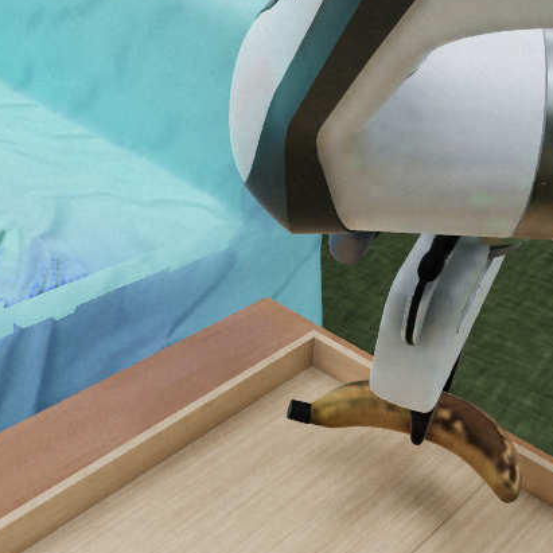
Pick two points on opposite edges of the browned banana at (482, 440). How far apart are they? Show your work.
Physical size: about 3.3 cm
Endpoints: (465, 462), (497, 422)
Apparent size = sqrt((497 - 465)^2 + (462 - 422)^2) = 51 px
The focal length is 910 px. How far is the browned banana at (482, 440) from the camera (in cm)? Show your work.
Distance from the camera = focal length * physical size / apparent size = 910 * 3.3 / 51 = 58.9 cm
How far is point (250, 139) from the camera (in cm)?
33.5
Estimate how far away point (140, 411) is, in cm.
69.9
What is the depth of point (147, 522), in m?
0.597
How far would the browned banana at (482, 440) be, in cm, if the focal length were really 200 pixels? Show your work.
Distance from the camera = focal length * physical size / apparent size = 200 * 3.3 / 51 = 12.9 cm
